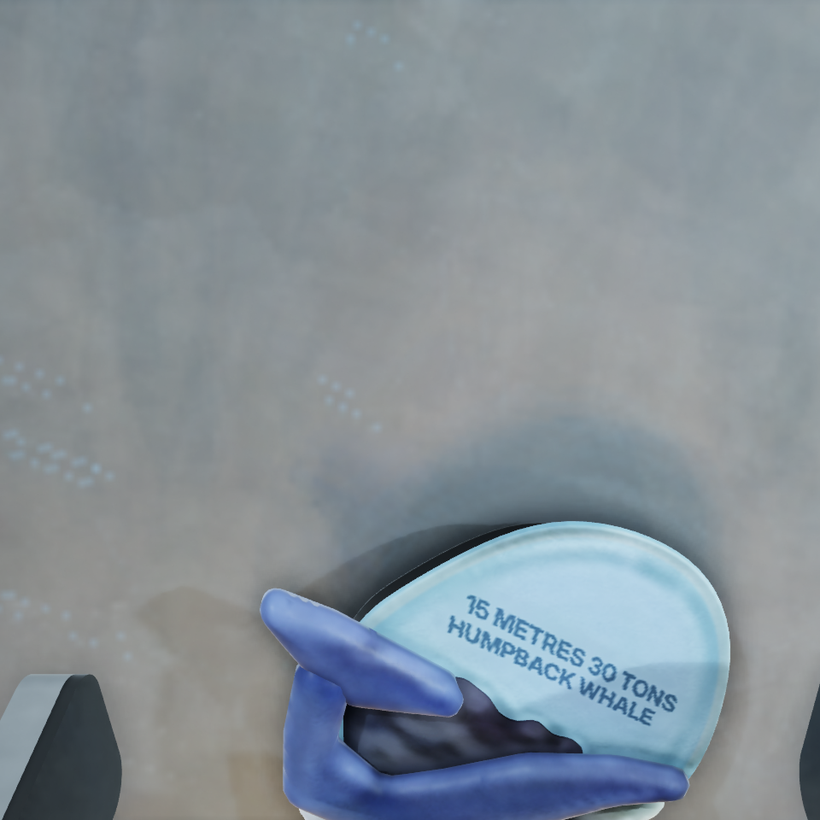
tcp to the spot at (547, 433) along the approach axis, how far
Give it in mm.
Close to 12 millimetres.

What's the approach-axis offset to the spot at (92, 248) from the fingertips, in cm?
That'd be 1.3 centimetres.

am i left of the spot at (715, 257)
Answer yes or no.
Yes.

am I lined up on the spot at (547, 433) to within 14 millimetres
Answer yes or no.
No.

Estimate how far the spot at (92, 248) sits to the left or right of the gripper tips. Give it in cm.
About 3.9 centimetres to the left, I think.

